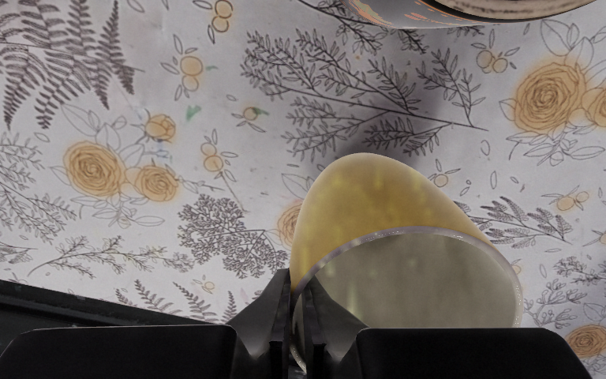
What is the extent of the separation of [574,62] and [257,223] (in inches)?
8.59

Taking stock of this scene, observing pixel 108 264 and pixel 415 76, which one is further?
pixel 108 264

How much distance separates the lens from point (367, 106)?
214mm

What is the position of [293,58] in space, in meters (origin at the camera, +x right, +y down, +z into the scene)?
(-0.006, -0.076, 0.202)

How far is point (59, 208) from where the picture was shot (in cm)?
24.5

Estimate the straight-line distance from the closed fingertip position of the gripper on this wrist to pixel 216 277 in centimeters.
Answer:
14.8

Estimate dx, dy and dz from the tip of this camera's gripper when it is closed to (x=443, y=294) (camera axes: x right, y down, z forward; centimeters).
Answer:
(6.9, 1.8, 2.2)

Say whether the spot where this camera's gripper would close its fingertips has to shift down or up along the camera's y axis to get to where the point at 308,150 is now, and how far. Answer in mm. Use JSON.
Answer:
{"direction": "up", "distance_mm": 56}

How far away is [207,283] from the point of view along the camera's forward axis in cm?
27.2

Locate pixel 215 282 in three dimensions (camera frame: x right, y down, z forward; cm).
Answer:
(-6.8, 7.2, 27.1)

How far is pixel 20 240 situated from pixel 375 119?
26.9 centimetres

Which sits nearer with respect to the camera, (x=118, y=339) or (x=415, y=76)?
(x=118, y=339)

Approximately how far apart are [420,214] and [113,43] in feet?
0.637

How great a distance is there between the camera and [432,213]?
0.112 metres

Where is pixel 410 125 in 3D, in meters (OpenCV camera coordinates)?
(0.067, -0.040, 0.218)

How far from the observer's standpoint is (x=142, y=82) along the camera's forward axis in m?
0.209

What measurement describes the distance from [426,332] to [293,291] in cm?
8.4

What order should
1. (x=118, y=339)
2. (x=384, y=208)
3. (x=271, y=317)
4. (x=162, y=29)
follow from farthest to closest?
(x=162, y=29) → (x=384, y=208) → (x=271, y=317) → (x=118, y=339)

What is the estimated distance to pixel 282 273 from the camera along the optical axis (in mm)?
134

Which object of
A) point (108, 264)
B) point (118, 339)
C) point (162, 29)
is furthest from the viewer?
point (108, 264)

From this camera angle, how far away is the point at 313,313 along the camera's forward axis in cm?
9.3

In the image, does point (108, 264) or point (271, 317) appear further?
point (108, 264)

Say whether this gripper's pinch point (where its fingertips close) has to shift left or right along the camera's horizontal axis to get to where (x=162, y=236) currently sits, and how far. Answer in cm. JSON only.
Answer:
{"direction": "left", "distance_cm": 9.9}

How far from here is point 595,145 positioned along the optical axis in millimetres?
222

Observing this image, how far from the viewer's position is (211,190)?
0.238m

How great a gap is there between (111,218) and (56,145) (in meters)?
0.059
